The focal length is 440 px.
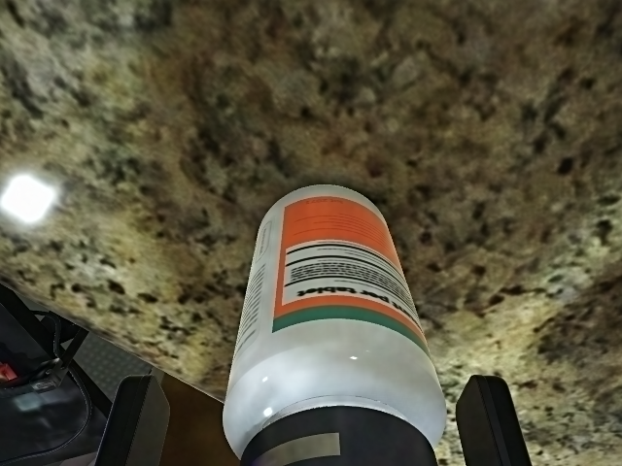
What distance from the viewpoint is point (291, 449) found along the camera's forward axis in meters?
0.074

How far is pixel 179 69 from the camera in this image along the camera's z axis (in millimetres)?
138

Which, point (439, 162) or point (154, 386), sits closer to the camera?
point (154, 386)

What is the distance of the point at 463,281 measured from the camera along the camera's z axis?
0.179 m

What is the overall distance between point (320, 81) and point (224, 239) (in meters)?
0.069

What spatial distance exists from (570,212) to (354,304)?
0.369 ft

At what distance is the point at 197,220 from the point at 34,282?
75 mm

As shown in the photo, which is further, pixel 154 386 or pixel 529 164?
pixel 529 164

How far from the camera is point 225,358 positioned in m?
0.199

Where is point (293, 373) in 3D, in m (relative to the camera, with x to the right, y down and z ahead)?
(-0.003, 0.027, 0.085)

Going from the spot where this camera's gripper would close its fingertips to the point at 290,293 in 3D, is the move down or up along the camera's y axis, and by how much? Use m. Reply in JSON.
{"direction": "up", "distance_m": 0.019}

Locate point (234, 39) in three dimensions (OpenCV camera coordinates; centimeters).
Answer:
(-2.3, -5.9, 13.4)

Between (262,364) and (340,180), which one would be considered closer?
(262,364)

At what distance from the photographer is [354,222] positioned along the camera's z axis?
0.132m

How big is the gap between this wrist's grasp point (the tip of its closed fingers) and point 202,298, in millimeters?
78

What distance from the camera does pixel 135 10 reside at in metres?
0.130

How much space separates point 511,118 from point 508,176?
21 millimetres

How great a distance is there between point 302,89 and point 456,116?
52 mm

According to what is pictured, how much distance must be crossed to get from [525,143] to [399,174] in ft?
0.142

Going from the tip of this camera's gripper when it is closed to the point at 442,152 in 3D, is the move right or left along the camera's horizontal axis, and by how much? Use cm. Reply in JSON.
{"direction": "right", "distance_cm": 4.5}

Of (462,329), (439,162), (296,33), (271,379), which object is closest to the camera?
(271,379)

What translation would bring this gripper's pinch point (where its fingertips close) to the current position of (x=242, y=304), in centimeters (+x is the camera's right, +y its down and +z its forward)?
(-2.9, -0.3, 6.5)

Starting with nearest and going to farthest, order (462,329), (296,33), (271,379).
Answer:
(271,379)
(296,33)
(462,329)

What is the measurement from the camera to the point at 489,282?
0.180m

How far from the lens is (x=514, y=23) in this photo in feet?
0.435

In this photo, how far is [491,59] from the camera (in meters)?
0.138

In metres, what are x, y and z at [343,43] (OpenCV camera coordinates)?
(0.010, -0.058, 0.135)
